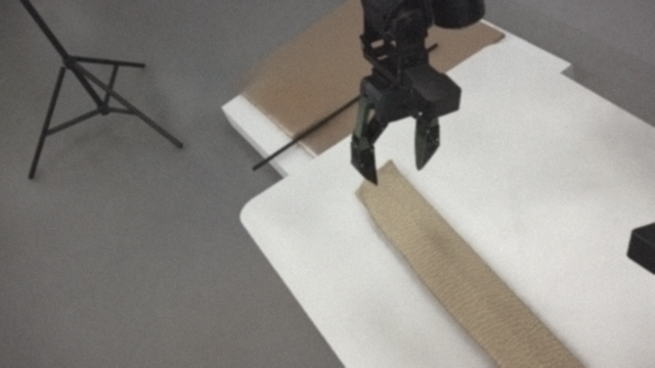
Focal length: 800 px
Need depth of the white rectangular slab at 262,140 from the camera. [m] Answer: 2.68 meters, roughly.
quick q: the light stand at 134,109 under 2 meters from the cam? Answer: No.
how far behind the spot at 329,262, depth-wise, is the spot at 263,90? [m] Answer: 1.60 meters.
